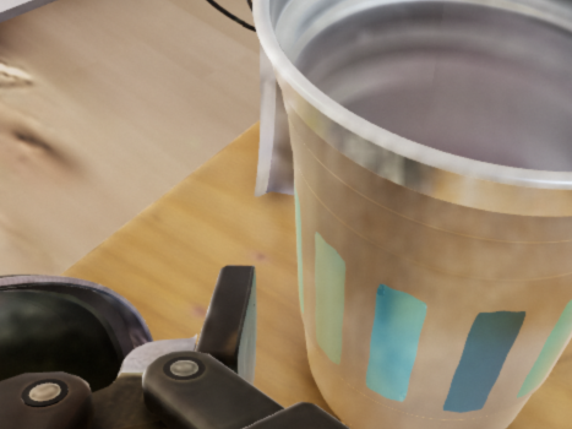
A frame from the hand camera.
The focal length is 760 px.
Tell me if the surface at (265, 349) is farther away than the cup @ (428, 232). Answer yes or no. yes
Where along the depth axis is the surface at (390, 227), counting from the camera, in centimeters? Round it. 14 centimeters
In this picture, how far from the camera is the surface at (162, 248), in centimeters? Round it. 27 centimeters
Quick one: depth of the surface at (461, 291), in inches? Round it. 6 inches
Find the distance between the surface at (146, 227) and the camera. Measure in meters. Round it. 0.28 meters
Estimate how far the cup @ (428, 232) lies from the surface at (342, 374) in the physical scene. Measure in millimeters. 69 millimeters
